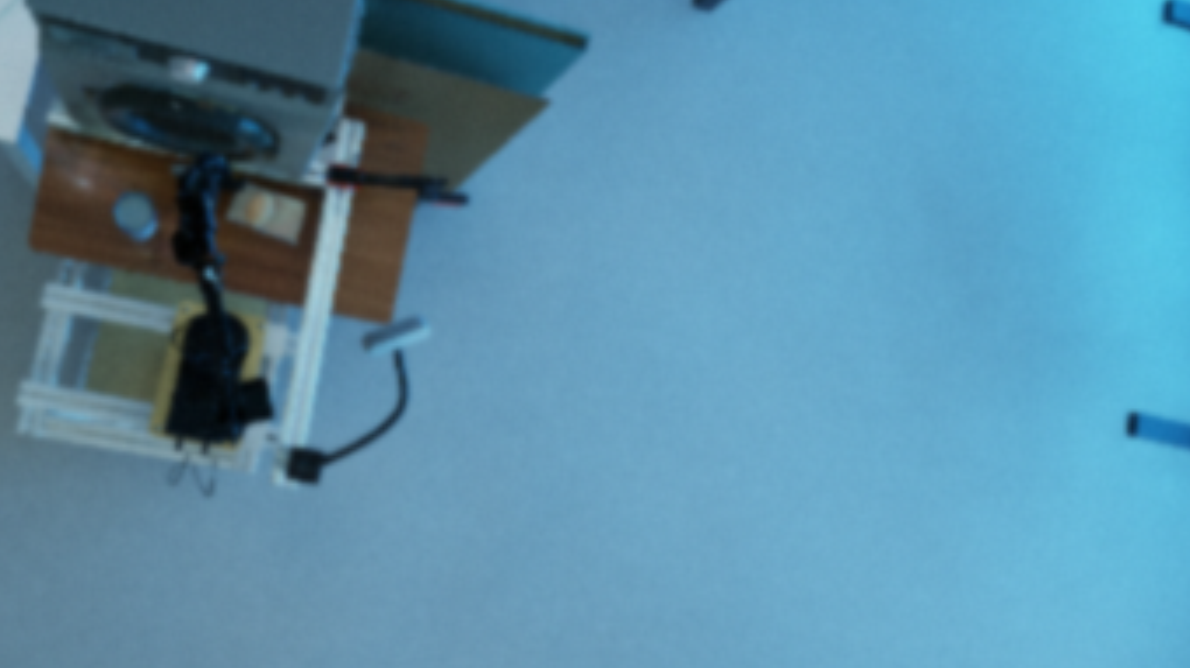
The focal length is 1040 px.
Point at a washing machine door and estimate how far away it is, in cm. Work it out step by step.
Pixel: (148, 120)
Opposite edges: (91, 102), (279, 149)
Apparent size = √((279 − 91)² + (149 − 102)²) = 194 px
Physical size ≈ 26.5 cm
Distance from the camera = focal length × physical size ÷ apparent size = 1040 × 26.5 ÷ 194 = 142.1 cm
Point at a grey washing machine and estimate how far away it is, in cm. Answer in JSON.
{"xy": [260, 33], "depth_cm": 130.3}
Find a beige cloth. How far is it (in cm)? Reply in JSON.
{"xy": [292, 215], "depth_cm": 177.1}
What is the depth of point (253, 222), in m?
1.728
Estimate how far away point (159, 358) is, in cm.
227.5
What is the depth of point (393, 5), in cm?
171.1
